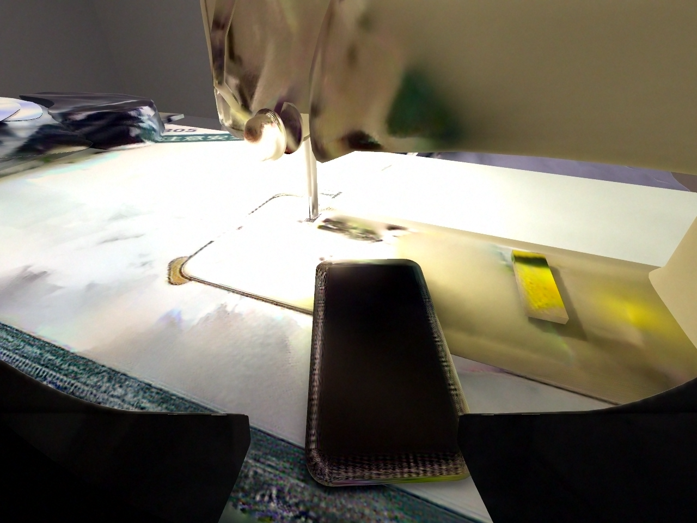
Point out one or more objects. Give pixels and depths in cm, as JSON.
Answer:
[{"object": "small yellow block", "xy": [539, 295], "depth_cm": 24.0}, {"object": "black phone", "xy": [366, 437], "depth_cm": 15.0}, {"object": "sewing machine tension knob", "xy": [266, 126], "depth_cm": 17.2}]

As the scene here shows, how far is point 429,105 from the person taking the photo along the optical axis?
164mm

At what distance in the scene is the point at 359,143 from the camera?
196 millimetres

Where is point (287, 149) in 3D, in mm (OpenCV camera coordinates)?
(-42, -77, 208)

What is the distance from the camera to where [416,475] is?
0.138m

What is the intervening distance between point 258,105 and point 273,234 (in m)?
0.147

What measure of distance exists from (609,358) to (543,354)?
0.145 feet

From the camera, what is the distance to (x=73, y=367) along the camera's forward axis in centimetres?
19.0

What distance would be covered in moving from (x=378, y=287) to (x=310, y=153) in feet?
0.487

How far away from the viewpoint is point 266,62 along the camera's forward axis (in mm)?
182

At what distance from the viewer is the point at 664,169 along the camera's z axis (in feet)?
0.523

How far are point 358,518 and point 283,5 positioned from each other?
258mm

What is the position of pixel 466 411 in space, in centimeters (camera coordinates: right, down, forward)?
(6.3, 7.9, 16.0)

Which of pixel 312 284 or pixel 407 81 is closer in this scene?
pixel 407 81

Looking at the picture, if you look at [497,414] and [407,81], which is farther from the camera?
[407,81]

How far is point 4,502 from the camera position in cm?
1.2

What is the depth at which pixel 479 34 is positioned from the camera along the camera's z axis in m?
0.145

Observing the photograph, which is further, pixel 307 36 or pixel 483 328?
pixel 483 328
